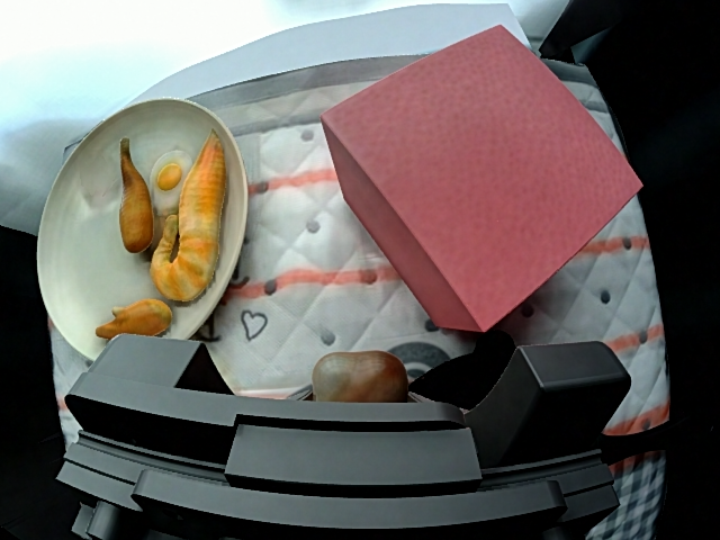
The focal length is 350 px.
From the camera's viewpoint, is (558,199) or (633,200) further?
(633,200)

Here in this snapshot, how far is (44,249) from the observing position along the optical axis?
0.681ft

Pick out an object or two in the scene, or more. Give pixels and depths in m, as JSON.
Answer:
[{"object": "pink cube", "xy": [455, 134], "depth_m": 0.122}, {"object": "brown chicken", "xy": [135, 232], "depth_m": 0.199}, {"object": "orange striped shrimp", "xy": [165, 275], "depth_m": 0.201}]

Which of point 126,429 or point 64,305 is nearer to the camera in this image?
point 126,429

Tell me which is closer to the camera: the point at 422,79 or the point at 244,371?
the point at 422,79

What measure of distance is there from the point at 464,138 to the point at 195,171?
16.9 cm

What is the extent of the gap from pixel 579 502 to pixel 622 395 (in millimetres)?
22

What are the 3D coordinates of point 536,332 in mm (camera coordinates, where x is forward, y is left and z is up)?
(205, -113, -40)

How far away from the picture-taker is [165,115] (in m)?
0.222

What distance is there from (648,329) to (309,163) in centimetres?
27.4

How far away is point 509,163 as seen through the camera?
0.119 metres

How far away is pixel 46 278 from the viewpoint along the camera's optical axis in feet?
0.670

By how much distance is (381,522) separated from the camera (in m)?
0.028

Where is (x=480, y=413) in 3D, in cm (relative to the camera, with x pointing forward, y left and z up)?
(6.6, -2.5, -3.0)

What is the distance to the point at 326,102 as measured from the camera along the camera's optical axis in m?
0.233

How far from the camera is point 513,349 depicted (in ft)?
0.607

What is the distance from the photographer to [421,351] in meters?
0.207
